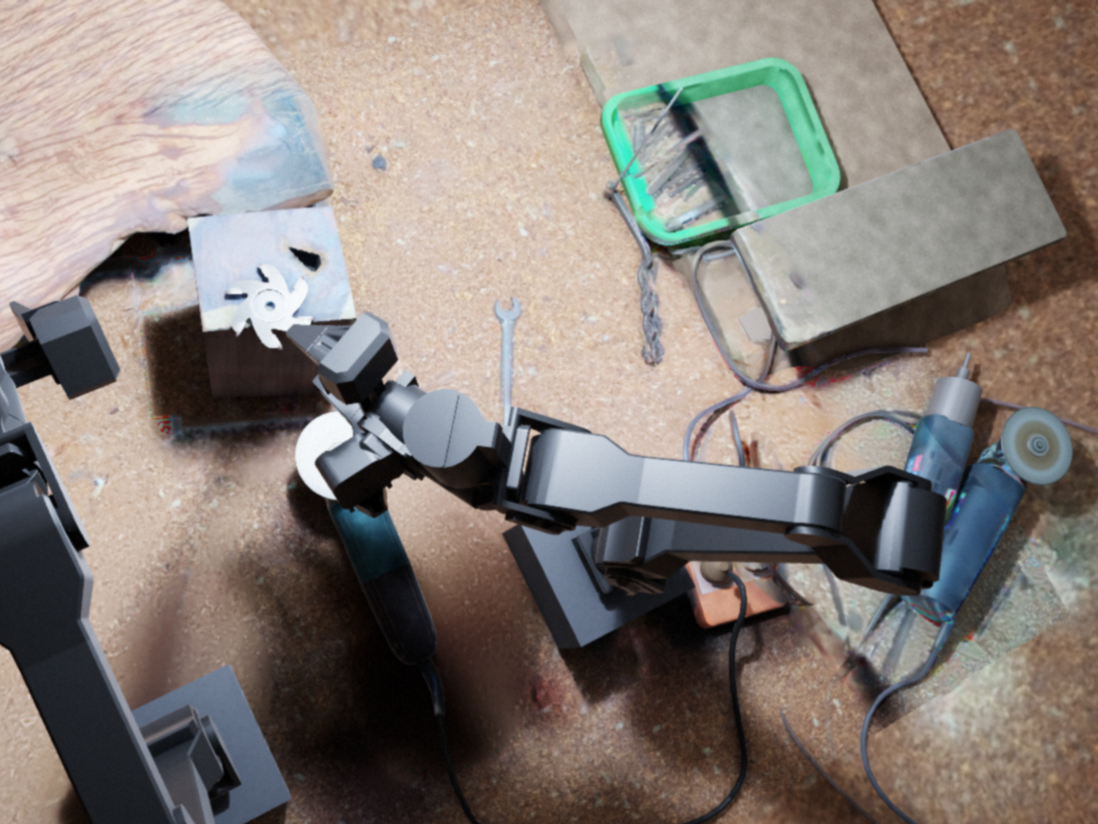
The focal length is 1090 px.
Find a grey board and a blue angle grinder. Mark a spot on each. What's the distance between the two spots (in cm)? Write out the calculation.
Grey board: at (809, 294), depth: about 120.6 cm
Blue angle grinder: at (963, 553), depth: about 126.4 cm
Gap in the image plane: about 35.0 cm
Depth gap = 126.4 - 120.6 = 5.8 cm
Distance = sqrt(gap in the image plane^2 + depth gap^2) = sqrt(35.0^2 + 5.8^2) = 35.5 cm
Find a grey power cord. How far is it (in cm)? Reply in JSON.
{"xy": [802, 379], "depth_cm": 129.8}
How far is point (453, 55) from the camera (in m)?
1.31
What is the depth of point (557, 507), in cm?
80.0
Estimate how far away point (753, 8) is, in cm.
136.2
